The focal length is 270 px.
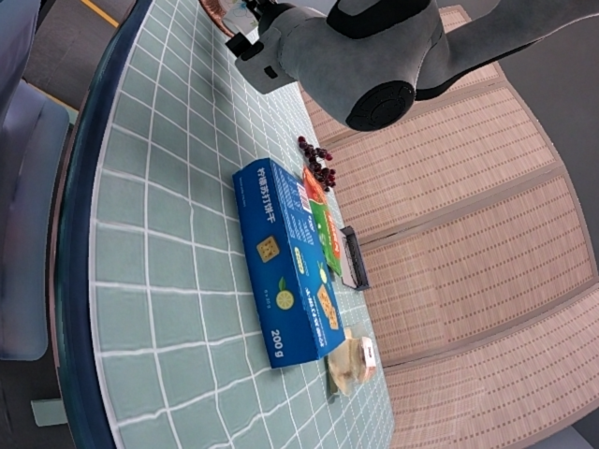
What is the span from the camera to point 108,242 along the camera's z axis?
0.132 meters

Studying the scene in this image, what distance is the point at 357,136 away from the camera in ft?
3.722

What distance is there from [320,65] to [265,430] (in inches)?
12.85

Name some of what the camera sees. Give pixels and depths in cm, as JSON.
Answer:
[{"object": "blue cookie box", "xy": [269, 243], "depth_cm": 25.9}, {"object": "dark red grapes", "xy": [328, 177], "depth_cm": 64.6}]

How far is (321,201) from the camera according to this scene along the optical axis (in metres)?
0.512

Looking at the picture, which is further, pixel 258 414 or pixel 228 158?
pixel 228 158

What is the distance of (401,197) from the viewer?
997mm

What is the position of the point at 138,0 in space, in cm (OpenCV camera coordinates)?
(-20.0, -27.9, 21.4)

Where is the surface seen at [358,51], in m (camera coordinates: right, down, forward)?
(0.051, -0.149, 0.198)

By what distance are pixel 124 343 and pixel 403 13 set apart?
0.316 meters

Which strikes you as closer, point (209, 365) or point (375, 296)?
point (209, 365)

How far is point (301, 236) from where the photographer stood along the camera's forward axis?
0.285 meters

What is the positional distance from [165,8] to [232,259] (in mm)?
343

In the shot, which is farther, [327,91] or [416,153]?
[416,153]

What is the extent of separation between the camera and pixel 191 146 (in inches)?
9.43

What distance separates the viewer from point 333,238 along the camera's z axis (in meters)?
0.496

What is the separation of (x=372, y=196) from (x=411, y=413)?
81.0cm

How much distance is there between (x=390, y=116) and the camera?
0.232 meters
